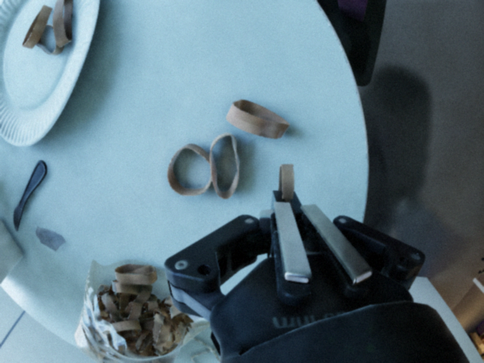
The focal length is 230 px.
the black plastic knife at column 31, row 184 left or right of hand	left
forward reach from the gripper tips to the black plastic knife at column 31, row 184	1.2 inches
